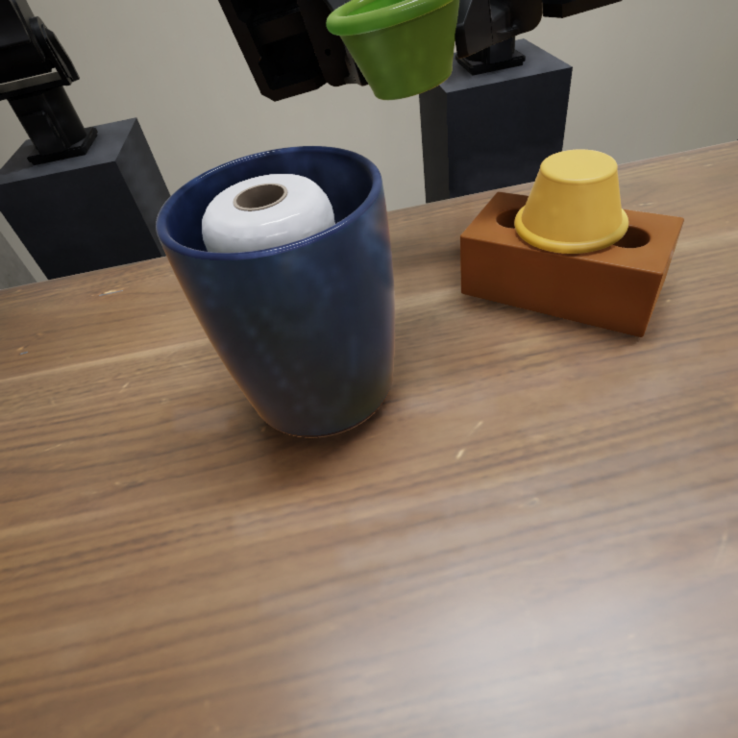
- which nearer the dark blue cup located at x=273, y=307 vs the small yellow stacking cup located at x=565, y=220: The dark blue cup.
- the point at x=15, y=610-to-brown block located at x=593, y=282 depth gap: 2 in.
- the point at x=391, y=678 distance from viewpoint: 6 in.
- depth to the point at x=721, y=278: 11 in.
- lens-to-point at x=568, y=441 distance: 9 in.
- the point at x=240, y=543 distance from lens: 8 in.
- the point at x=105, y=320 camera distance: 13 in.
